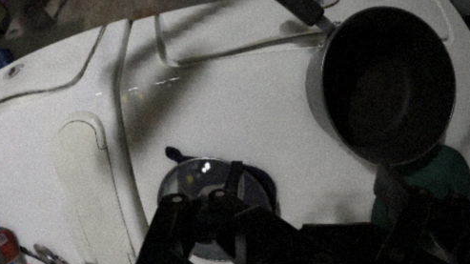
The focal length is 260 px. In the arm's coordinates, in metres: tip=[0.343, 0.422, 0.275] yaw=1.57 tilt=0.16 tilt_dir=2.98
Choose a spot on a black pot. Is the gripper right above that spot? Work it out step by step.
Black pot: at (381, 116)
Where the gripper would land: (281, 126)
Offset right in the picture ~ 0.158 m
Offset up in the picture ~ 0.020 m
Picture right, in the arm's axes = (cos(yaw), sin(yaw)) = (cos(1.57), sin(1.57)) = (0.001, 1.000)
Picture up, in the arm's axes = (-sin(yaw), cos(yaw)) = (-1.000, 0.001)
Move = offset right * picture right + offset up * picture up = 0.158 * (0.001, 1.000) + 0.020 * (-1.000, 0.001) = (-0.020, 0.158) m
Target = tip + move = (0.343, 0.422) + (-0.020, 0.158) = (0.323, 0.580) m
Length of the move = sqrt((-0.020)**2 + 0.158**2) = 0.159 m
Lined up (within 0.02 m)? 0.159 >= 0.02, so no
